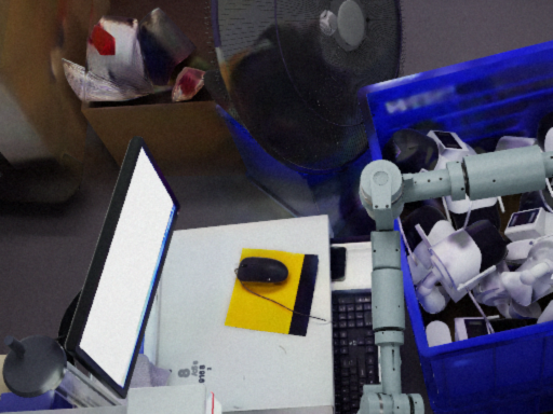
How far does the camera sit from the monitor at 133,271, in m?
approx. 1.98 metres
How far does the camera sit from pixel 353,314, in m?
approx. 2.26 metres
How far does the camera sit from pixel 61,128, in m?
approx. 3.31 metres
